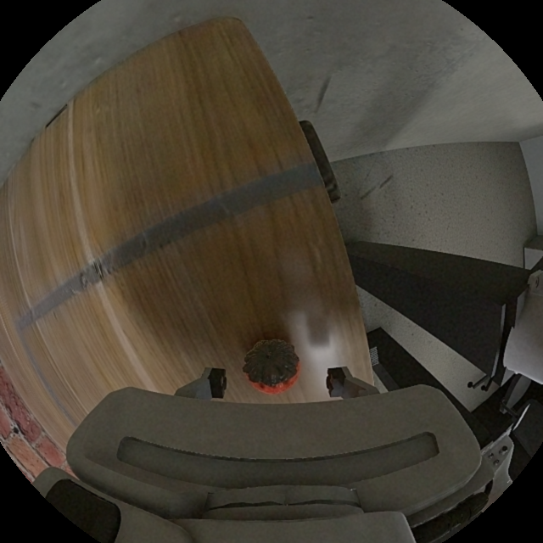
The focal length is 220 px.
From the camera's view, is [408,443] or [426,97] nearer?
[408,443]

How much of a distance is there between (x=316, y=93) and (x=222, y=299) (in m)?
0.444

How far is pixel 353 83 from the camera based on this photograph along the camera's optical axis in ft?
1.036

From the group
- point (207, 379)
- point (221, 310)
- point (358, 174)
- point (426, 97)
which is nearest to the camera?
point (207, 379)

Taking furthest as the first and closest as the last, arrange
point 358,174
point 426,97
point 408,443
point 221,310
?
point 358,174, point 426,97, point 221,310, point 408,443

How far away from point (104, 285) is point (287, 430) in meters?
0.194

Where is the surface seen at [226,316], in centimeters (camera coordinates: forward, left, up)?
(17.2, 3.6, -3.6)

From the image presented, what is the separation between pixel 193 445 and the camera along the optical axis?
70 millimetres

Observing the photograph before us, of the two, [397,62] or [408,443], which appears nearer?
[408,443]

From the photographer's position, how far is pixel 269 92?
0.459 ft

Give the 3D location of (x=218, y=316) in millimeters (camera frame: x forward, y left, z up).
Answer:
(172, 43, -37)

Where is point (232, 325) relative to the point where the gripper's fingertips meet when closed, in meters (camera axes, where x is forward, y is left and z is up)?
(0.019, 0.035, 0.036)

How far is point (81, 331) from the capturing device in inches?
6.91

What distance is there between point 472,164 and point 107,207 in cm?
183.8

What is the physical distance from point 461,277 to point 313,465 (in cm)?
41.8

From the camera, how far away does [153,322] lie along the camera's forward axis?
6.81 inches

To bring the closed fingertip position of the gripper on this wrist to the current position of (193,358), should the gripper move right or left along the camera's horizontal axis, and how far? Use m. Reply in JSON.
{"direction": "left", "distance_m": 0.074}

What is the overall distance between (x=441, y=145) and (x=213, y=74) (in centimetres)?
148.8

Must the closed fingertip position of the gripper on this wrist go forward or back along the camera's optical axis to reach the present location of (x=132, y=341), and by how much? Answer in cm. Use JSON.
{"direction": "forward", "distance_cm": 2.2}

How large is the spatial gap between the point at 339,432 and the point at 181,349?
0.488 feet

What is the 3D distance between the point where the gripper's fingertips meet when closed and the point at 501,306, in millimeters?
316

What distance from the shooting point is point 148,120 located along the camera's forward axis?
14.1 centimetres

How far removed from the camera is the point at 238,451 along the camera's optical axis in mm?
70

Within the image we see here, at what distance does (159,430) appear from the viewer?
75 millimetres

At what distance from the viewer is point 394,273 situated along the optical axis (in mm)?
509

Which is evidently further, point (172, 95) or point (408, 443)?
point (172, 95)

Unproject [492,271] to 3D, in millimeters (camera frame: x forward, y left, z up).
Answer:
(259, -404, -1)
